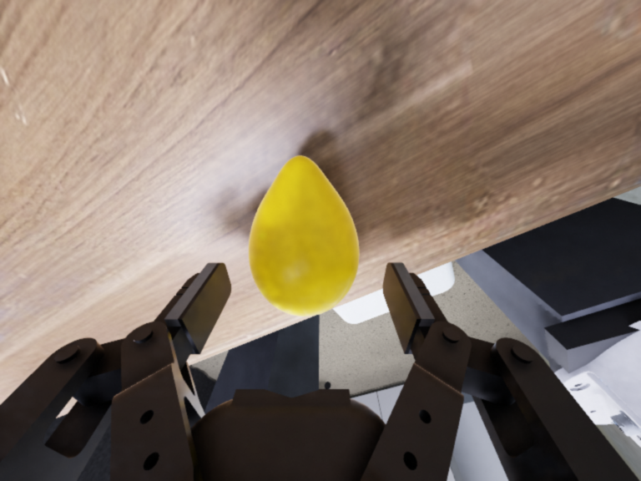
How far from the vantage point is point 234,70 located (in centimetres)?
9.8

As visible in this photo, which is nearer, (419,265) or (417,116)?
(417,116)

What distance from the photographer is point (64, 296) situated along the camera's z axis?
0.577ft

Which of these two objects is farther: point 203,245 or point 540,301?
point 540,301

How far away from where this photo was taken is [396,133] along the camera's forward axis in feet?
0.37

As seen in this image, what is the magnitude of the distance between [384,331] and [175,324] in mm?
1695

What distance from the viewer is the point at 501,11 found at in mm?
88

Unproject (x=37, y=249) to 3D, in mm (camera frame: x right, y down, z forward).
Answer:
(-207, 6, 151)

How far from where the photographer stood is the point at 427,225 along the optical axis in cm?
14.0

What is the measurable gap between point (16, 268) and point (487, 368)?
304 millimetres

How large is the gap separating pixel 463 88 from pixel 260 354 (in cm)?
43.4

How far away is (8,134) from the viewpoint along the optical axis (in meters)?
0.11

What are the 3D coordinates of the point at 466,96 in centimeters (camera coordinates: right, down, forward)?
(7.3, -7.2, 10.3)

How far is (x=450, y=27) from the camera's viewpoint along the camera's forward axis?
90 mm

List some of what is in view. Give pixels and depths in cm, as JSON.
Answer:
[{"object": "yellow lemon", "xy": [324, 267], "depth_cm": 8.7}]

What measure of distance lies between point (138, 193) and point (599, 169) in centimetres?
27.7

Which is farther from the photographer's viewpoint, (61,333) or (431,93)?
(61,333)

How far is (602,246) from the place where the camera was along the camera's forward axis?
0.691ft
